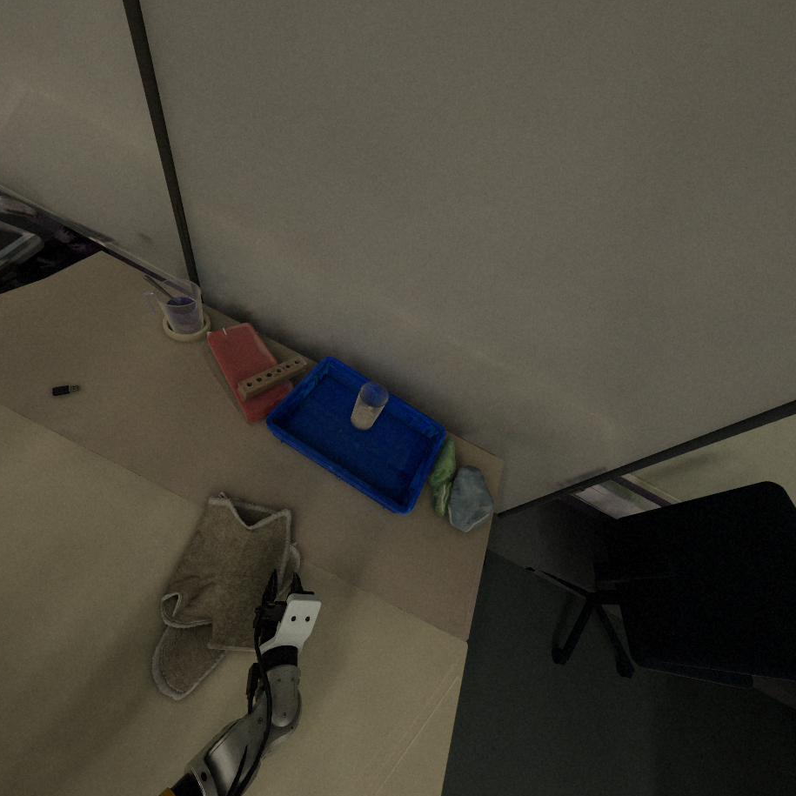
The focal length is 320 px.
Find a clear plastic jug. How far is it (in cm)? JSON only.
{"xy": [191, 318], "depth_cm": 73.9}
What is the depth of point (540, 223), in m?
0.543
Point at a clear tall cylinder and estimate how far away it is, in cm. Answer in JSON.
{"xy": [376, 402], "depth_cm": 77.4}
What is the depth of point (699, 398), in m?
0.706
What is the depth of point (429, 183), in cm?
54.9
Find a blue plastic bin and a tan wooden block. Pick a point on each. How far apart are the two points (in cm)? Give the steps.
Blue plastic bin: at (315, 404), depth: about 78.5 cm
Tan wooden block: at (250, 387), depth: about 68.2 cm
Gap across the image: about 11.9 cm
Depth gap = 78.5 - 68.2 = 10.3 cm
Distance = sqrt(gap across the image^2 + depth gap^2) = sqrt(11.9^2 + 10.3^2) = 15.7 cm
